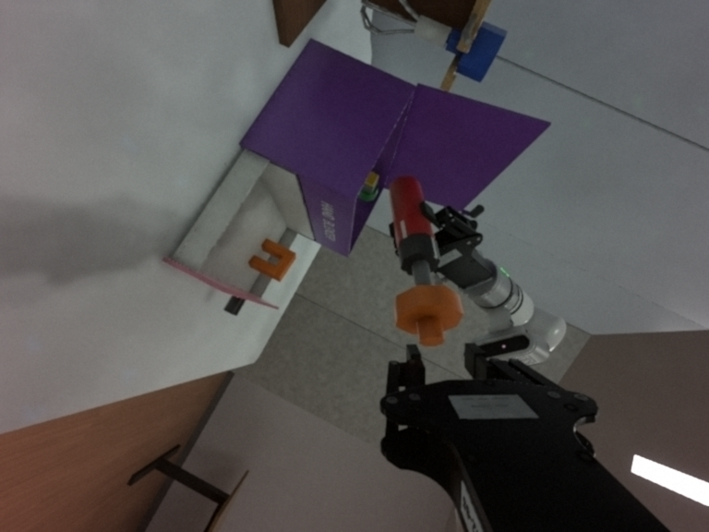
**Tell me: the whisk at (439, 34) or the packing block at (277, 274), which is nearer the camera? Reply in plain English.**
For the whisk at (439, 34) versus the packing block at (277, 274), closer to the camera is the whisk.

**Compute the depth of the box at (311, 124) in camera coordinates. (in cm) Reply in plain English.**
The z-distance from the camera to the box at (311, 124) is 27.2 cm.

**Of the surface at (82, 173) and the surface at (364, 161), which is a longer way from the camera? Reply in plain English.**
Of the pair the surface at (82, 173) and the surface at (364, 161), the one farther out is the surface at (364, 161).

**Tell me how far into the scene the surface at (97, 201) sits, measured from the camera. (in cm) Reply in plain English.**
The estimated depth of the surface at (97, 201) from the camera is 16.8 cm.

